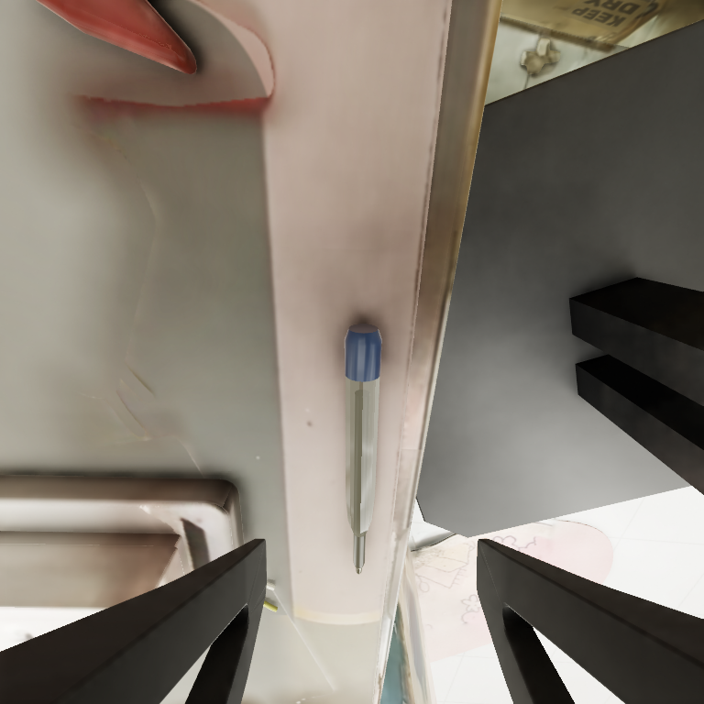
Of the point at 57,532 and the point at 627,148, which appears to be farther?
the point at 627,148

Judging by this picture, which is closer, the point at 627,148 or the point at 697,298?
the point at 697,298

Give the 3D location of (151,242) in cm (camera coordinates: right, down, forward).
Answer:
(-6.5, -3.5, 10.7)

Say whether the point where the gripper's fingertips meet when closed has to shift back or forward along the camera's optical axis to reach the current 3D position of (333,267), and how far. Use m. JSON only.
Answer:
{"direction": "forward", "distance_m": 0.025}

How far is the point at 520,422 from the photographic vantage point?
0.481 meters

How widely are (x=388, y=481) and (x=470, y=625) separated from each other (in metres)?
1.296

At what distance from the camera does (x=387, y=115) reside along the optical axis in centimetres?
9.4

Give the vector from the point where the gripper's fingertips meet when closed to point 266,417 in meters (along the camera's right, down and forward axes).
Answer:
(-0.039, -0.028, 0.048)

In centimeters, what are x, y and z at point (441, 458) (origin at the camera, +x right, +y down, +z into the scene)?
(13.6, 16.3, 50.6)

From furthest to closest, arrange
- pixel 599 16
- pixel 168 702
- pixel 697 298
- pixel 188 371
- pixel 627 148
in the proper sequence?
1. pixel 599 16
2. pixel 627 148
3. pixel 697 298
4. pixel 168 702
5. pixel 188 371

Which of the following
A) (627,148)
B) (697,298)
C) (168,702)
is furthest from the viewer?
(627,148)

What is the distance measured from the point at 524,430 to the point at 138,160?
0.529 metres

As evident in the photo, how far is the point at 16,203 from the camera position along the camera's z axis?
4.05 inches

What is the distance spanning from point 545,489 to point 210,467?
56.1 centimetres

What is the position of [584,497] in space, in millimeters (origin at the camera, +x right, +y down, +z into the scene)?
(375, 234, 536)

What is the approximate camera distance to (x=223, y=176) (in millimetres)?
100

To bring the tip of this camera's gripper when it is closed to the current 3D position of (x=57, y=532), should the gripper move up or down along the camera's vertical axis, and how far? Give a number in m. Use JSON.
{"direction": "down", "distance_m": 0.020}

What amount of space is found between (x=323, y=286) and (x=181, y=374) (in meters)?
0.064

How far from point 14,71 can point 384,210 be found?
10.8 centimetres

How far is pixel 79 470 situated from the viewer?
0.143 m

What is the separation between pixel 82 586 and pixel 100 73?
0.531ft

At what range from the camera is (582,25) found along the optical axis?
47.3cm

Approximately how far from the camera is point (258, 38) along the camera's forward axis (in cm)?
8.8

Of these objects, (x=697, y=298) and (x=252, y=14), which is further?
(x=697, y=298)

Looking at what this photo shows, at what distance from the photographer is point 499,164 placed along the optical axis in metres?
0.355

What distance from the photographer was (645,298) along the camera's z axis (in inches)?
13.79

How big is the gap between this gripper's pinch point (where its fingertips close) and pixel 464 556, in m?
1.063
